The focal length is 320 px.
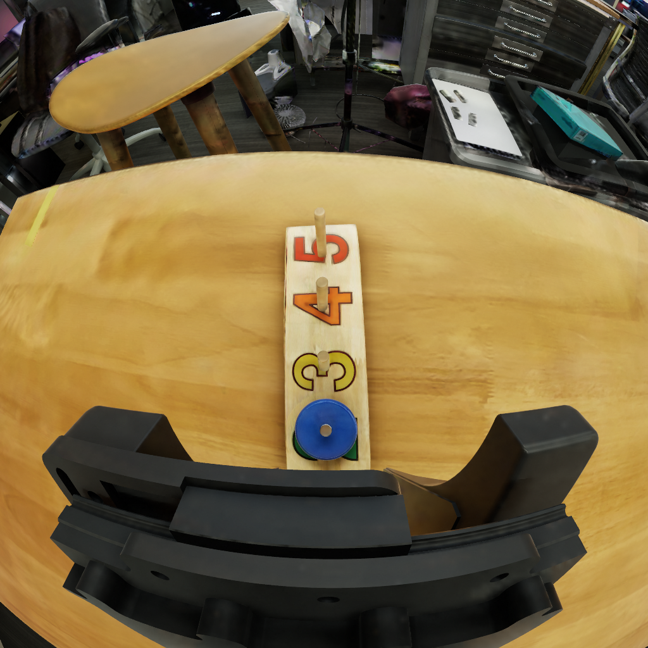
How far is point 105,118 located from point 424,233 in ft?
1.38

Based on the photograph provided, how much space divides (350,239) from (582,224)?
0.26 m

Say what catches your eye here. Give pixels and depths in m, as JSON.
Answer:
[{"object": "blue ring", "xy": [317, 411], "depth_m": 0.187}, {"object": "wooden stool", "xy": [132, 85], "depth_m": 0.308}]

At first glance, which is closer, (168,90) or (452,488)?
(452,488)

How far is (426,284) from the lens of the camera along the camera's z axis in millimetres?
232

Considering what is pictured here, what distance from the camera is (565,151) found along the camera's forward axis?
0.57 metres

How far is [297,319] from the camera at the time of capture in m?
0.22

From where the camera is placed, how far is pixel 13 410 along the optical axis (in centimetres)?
21.3

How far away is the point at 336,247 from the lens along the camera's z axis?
0.23m

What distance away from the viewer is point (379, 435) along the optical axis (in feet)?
0.67

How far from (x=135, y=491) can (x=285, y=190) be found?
0.27 m

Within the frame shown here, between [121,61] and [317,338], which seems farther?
[121,61]

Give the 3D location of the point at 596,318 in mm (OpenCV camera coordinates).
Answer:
(253, -5, 218)

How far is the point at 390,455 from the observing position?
0.20 meters

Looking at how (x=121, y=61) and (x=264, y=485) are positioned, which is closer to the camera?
(x=264, y=485)

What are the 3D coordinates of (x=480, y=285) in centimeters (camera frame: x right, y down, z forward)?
(12.5, -3.1, 23.1)

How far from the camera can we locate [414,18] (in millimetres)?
795

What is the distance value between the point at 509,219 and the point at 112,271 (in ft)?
1.22
